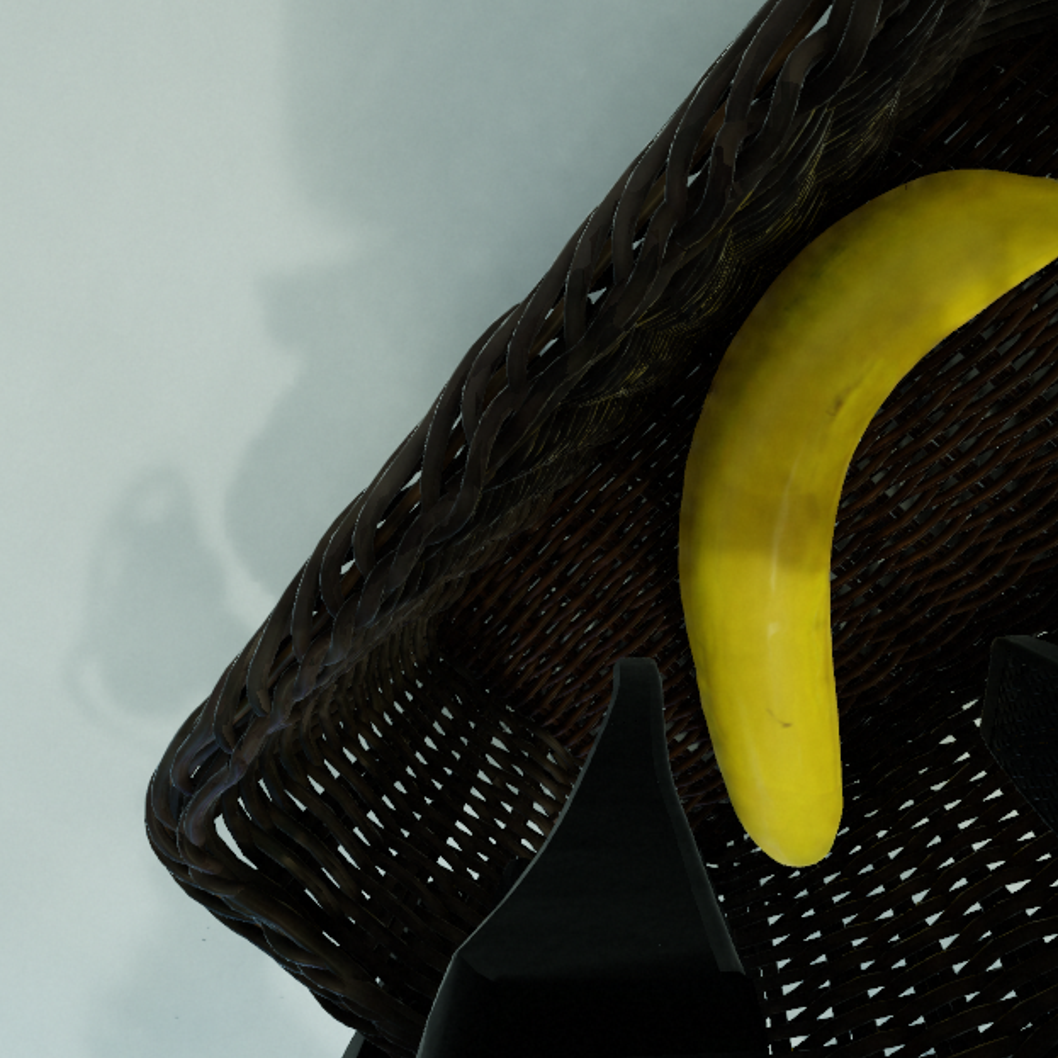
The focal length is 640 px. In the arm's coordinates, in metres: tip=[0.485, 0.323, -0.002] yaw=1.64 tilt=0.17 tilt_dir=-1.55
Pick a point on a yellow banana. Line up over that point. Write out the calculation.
Yellow banana: at (731, 561)
Going straight down, the gripper lands at: (780, 599)
Offset right in the picture: about -0.011 m
Offset up in the picture: about 0.009 m
Picture right, in the arm's axes = (cos(yaw), sin(yaw)) = (cos(1.64), sin(1.64)) = (-0.069, 0.998)
Picture up, in the arm's axes = (-sin(yaw), cos(yaw)) = (-0.998, -0.069)
Move = offset right * picture right + offset up * picture up = -0.011 * (-0.069, 0.998) + 0.009 * (-0.998, -0.069) = (-0.008, -0.012) m
Goal = tip + move = (0.485, 0.323) + (-0.008, -0.012) = (0.477, 0.311) m
Length of the move = sqrt((-0.008)^2 + (-0.012)^2) = 0.014 m
Lined up before moving (within 0.02 m)? 0.014 < 0.02, so yes
